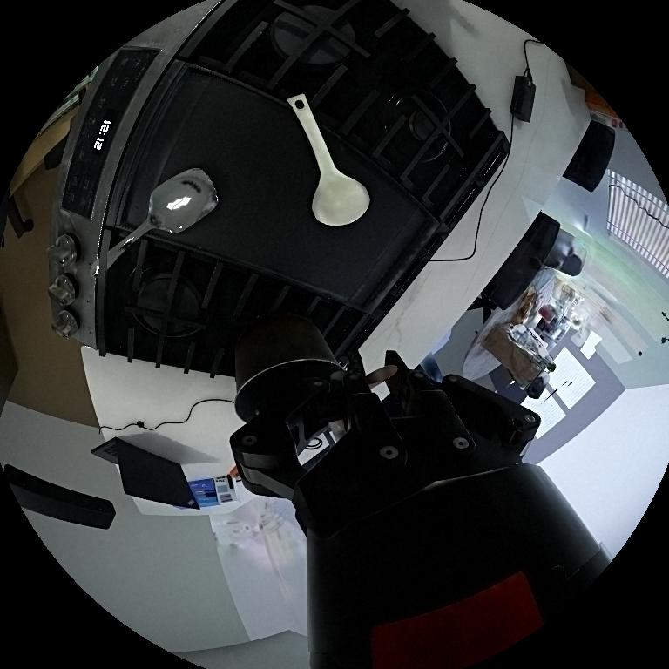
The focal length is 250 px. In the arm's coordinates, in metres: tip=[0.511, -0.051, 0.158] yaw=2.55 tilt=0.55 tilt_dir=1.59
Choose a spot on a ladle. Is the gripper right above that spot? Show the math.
Ladle: at (333, 194)
Going straight down, the gripper lands at: (291, 235)
Offset right in the picture ≈ 0.063 m
Offset up in the picture ≈ 0.059 m
Picture right, in the arm's axes = (cos(yaw), sin(yaw)) = (cos(2.55), sin(2.55)) = (-0.830, 0.558)
Picture up, in the arm's axes = (-sin(yaw), cos(yaw)) = (-0.558, -0.830)
Move = offset right * picture right + offset up * picture up = 0.063 * (-0.830, 0.558) + 0.059 * (-0.558, -0.830) = (-0.085, -0.014) m
Target = tip + move = (0.511, -0.051) + (-0.085, -0.014) = (0.426, -0.065) m
Distance to move = sqrt((-0.085)^2 + (-0.014)^2) = 0.086 m
Lined up (within 0.02 m)? 0.086 >= 0.02, so no
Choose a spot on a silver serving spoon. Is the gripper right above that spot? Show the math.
Silver serving spoon: at (184, 192)
Going straight down, the gripper lands at: (291, 235)
Offset right in the picture ≈ -0.138 m
Offset up in the picture ≈ 0.092 m
Picture right, in the arm's axes = (cos(yaw), sin(yaw)) = (cos(2.55), sin(2.55)) = (-0.830, 0.558)
Picture up, in the arm's axes = (-sin(yaw), cos(yaw)) = (-0.558, -0.830)
Move = offset right * picture right + offset up * picture up = -0.138 * (-0.830, 0.558) + 0.092 * (-0.558, -0.830) = (0.063, -0.153) m
Target = tip + move = (0.511, -0.051) + (0.063, -0.153) = (0.574, -0.204) m
Distance to move = sqrt(0.063^2 + (-0.153)^2) = 0.165 m
Lined up (within 0.02 m)? 0.165 >= 0.02, so no
